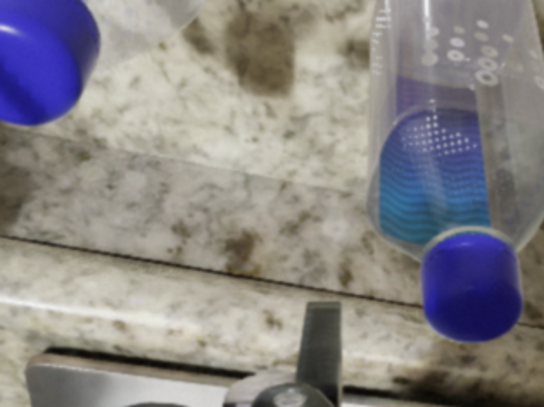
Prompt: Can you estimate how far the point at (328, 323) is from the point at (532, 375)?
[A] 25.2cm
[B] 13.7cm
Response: [A]

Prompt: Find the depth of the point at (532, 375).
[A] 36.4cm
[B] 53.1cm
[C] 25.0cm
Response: [A]

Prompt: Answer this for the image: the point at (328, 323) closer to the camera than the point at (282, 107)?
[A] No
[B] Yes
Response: [B]

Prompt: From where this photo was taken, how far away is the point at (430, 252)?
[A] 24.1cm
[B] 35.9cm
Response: [A]

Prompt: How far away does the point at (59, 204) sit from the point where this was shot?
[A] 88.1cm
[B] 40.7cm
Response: [B]

